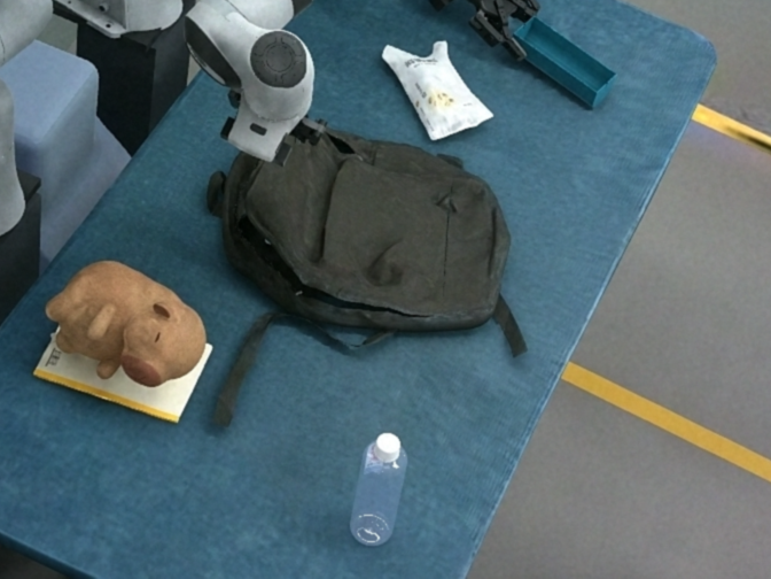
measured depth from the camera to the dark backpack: 2.84 meters
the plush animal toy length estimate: 0.20 meters
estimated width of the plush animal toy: 0.14 meters
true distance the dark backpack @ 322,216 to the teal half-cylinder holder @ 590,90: 0.54 meters
